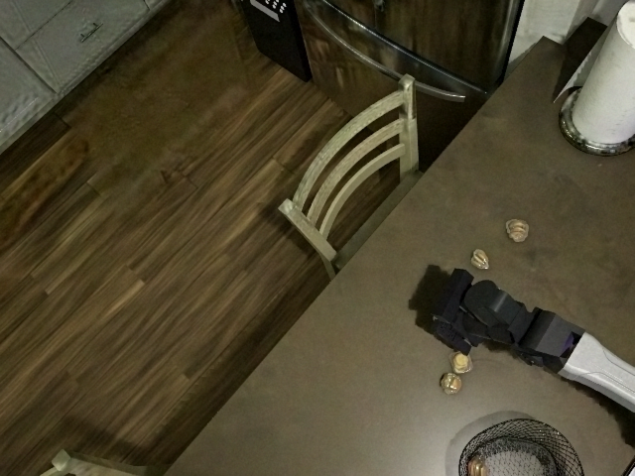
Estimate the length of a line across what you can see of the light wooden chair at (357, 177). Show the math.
Physical span ≈ 43.4 cm
Opposite edges: (305, 238), (416, 110)
Span in the image = √((416 − 305)² + (238 − 110)²) = 169 px
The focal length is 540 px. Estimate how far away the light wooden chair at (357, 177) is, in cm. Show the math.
Distance = focal length × physical span / span in the image = 540 × 43.4 / 169 = 138.7 cm
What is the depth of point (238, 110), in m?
2.496
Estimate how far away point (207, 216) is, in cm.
231.6
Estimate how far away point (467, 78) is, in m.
1.551
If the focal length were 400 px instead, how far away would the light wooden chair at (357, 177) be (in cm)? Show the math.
Distance = focal length × physical span / span in the image = 400 × 43.4 / 169 = 102.7 cm
